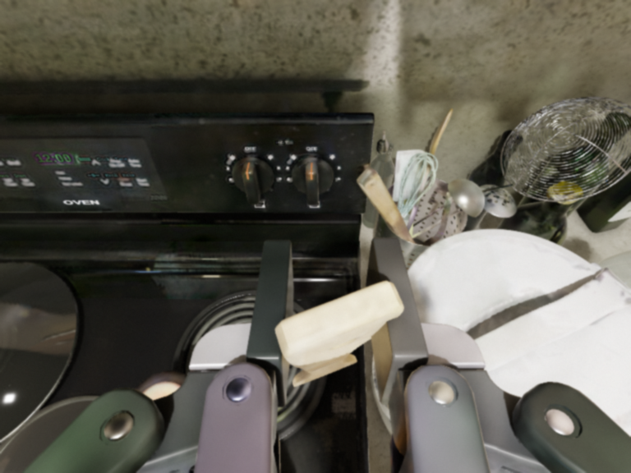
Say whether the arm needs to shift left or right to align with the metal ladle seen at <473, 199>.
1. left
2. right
2

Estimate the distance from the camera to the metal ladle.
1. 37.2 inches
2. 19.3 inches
2

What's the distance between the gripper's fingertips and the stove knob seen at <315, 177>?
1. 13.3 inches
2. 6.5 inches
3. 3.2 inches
1

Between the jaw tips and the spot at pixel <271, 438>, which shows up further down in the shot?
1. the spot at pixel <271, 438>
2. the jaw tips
1

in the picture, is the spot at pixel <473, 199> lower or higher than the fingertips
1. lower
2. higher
2

